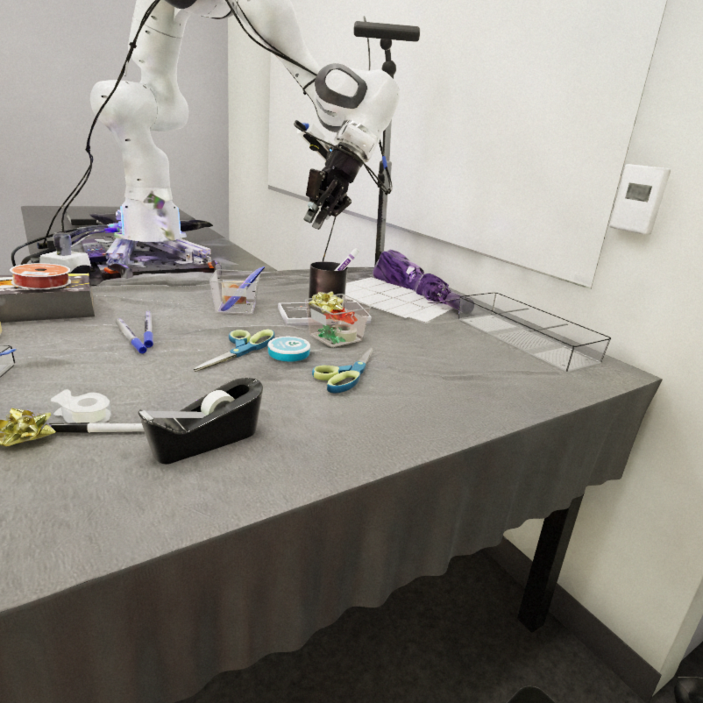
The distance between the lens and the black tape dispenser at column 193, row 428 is 64.1 centimeters.
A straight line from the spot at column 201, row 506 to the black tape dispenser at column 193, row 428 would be 10.6 centimeters long.
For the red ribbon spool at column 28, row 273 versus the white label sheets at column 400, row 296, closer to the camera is the red ribbon spool.
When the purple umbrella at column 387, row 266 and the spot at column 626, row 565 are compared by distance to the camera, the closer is the spot at column 626, row 565.
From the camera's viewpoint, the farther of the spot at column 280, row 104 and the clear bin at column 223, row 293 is the spot at column 280, row 104.
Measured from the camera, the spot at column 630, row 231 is 98.7 centimeters away.
